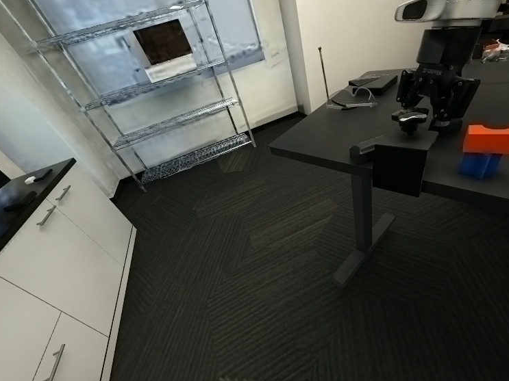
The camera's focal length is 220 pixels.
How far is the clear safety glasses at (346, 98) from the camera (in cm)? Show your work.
Physical span ≈ 14.3 cm
Endpoints: (326, 101), (373, 96)
Span in pixels = √((373 - 326)² + (101 - 96)²) = 47 px
Depth = focal length × physical span / span in pixels = 220 × 14.3 / 47 = 66.9 cm
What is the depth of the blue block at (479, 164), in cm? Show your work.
Physical span ≈ 4.1 cm
Endpoints: (479, 179), (480, 152)
Span in pixels = √((480 - 479)² + (179 - 152)²) = 27 px
Depth = focal length × physical span / span in pixels = 220 × 4.1 / 27 = 33.4 cm
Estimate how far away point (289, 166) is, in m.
2.068
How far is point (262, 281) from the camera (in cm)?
120.7
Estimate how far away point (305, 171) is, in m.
1.945
